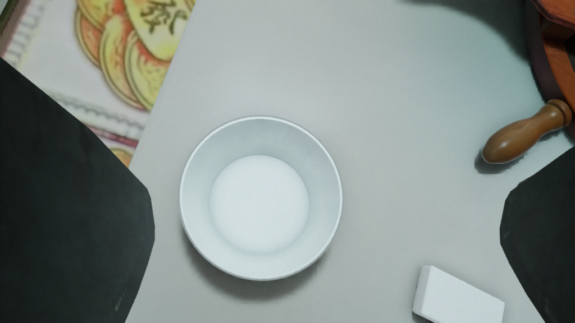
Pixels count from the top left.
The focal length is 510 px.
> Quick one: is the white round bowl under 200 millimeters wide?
yep
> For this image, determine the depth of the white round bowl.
426 millimeters
